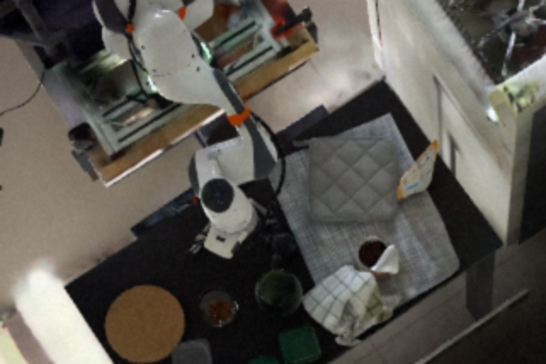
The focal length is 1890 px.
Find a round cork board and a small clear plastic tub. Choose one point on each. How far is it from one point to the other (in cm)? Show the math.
Round cork board: at (160, 325), depth ~ 435.4 cm
Small clear plastic tub: at (184, 356), depth ~ 434.0 cm
Offset in the image plane ~ 9.0 cm
Depth offset = 435.4 - 434.0 = 1.4 cm
Distance = sqrt(offset in the image plane**2 + depth offset**2) = sqrt(9.0**2 + 1.4**2) = 9.1 cm
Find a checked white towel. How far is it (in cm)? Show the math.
Location: (337, 310)
Edges: (322, 326), (375, 282)
Apparent size = sqrt((375 - 322)**2 + (326 - 282)**2) = 69 px
Real size ~ 16.1 cm
Distance from the camera = focal length * real size / apparent size = 1890 * 16.1 / 69 = 441.0 cm
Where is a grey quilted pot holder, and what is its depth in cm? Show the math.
Location: (347, 165)
Edges: (308, 179), (397, 179)
Apparent size = 397 - 308 = 89 px
Real size ~ 21.1 cm
Distance from the camera = focal length * real size / apparent size = 1890 * 21.1 / 89 = 448.1 cm
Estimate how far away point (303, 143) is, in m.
4.474
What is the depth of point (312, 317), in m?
4.342
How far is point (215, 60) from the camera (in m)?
4.500
